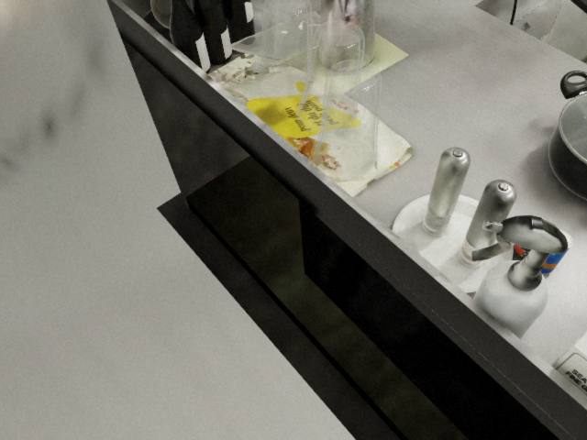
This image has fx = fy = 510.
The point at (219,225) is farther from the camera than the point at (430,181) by 38.8 inches.
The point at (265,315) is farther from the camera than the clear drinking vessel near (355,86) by 38.2 inches.
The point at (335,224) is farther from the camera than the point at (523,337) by 6.4 inches.
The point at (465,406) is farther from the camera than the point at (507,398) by 8.9 inches.
